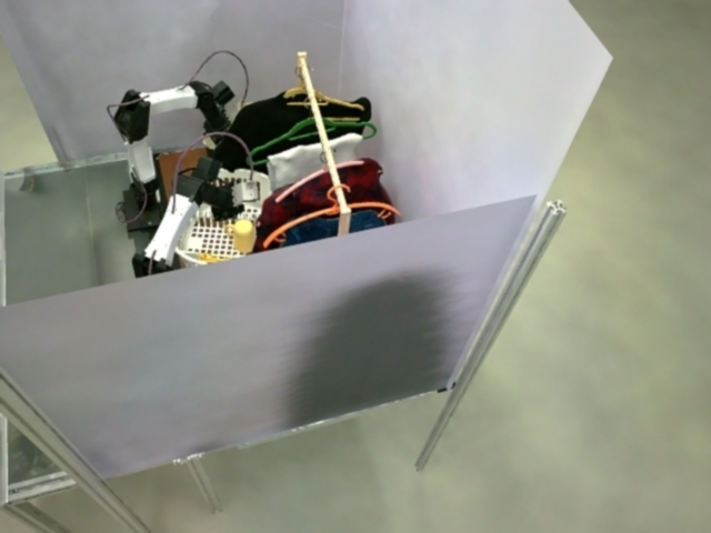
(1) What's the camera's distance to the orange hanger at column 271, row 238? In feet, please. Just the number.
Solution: 5.6
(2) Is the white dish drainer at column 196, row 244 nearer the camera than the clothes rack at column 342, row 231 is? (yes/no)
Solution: no
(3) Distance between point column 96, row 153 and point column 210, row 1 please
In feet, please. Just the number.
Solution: 2.5
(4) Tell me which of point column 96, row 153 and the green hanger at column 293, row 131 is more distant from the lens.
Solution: point column 96, row 153
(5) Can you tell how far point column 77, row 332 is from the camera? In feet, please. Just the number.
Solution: 3.7
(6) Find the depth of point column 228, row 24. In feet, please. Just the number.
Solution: 6.9
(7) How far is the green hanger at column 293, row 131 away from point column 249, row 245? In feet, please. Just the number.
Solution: 1.6
